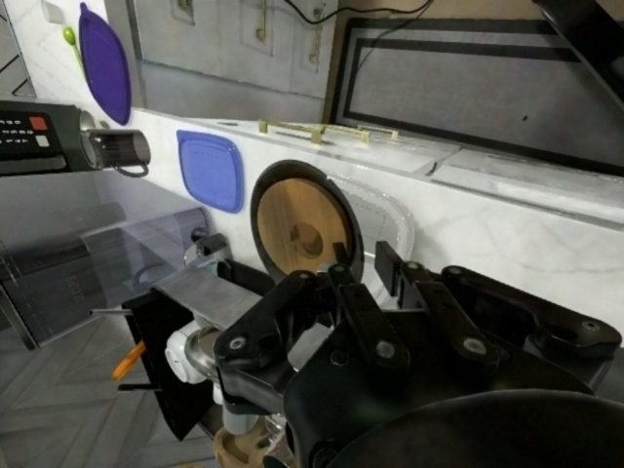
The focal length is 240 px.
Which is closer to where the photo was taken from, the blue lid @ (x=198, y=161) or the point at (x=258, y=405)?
The point at (x=258, y=405)
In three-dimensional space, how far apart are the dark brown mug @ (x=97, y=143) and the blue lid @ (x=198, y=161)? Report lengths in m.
0.187 m
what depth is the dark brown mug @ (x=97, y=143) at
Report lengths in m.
0.419 m
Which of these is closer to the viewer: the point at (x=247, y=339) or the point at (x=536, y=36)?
The point at (x=247, y=339)
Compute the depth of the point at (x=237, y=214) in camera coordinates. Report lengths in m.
0.396 m
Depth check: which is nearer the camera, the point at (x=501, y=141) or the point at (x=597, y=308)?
The point at (x=597, y=308)
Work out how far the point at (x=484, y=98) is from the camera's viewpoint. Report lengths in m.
0.874 m
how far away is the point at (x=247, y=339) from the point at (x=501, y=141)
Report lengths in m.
1.147 m
